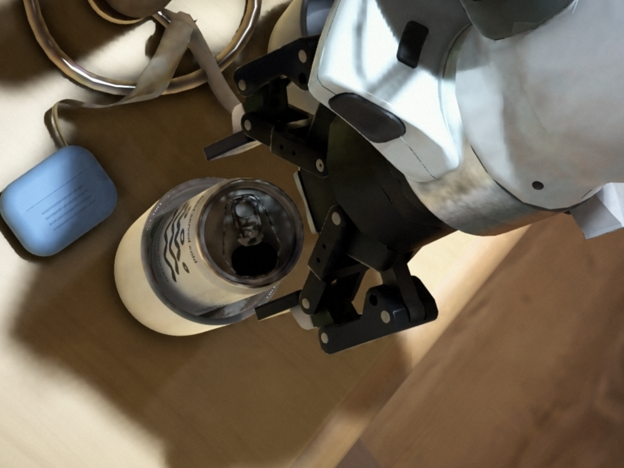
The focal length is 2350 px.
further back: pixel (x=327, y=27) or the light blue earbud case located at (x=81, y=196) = the light blue earbud case located at (x=81, y=196)
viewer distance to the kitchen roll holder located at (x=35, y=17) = 1.28 m
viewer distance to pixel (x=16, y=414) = 1.25 m
